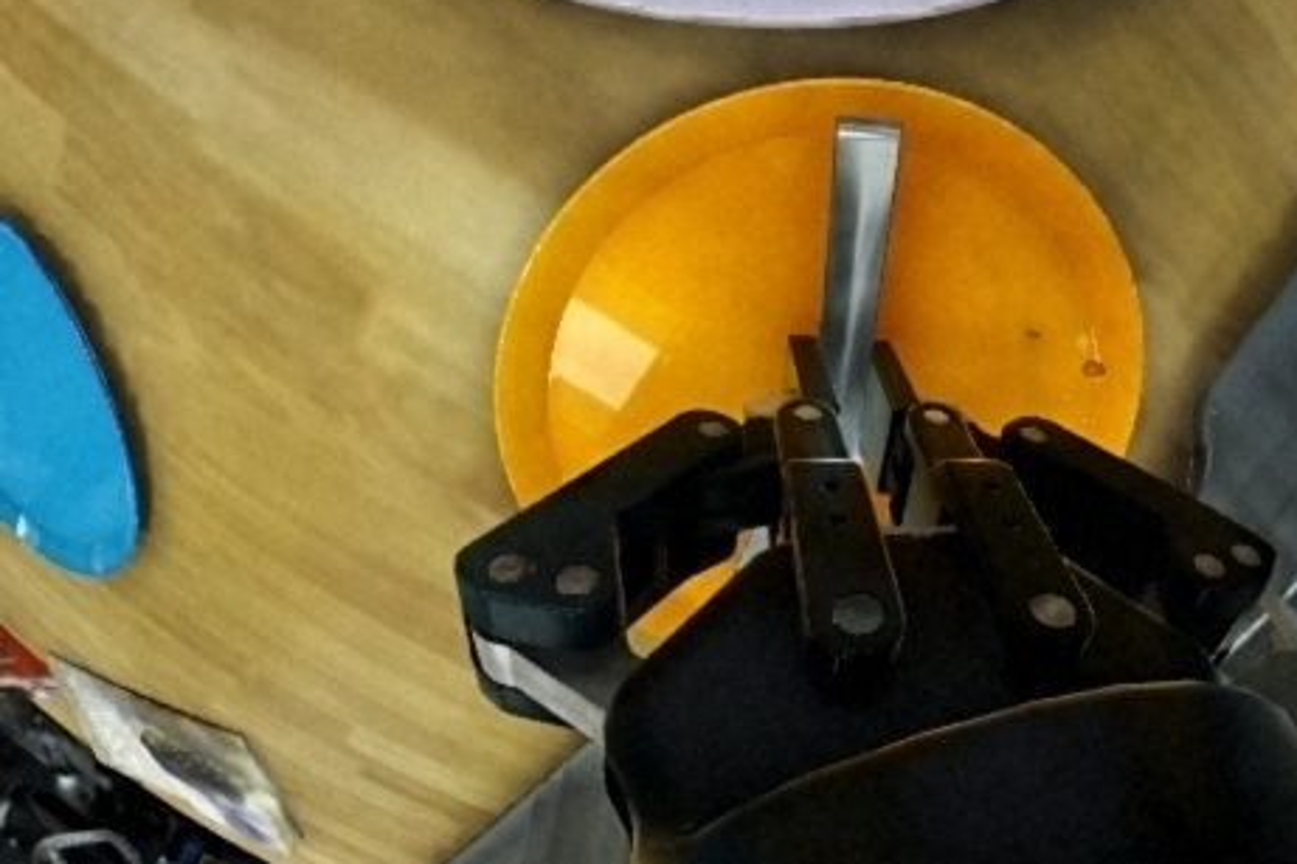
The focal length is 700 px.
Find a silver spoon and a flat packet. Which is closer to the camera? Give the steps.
Silver spoon: pixel (865, 147), depth ≈ 13.5 cm
Flat packet: pixel (108, 727), depth ≈ 28.7 cm
Depths: 13.5 < 28.7
Closer to the camera: silver spoon
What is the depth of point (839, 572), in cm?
8.2
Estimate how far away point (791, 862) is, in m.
0.039
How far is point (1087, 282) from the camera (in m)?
0.165
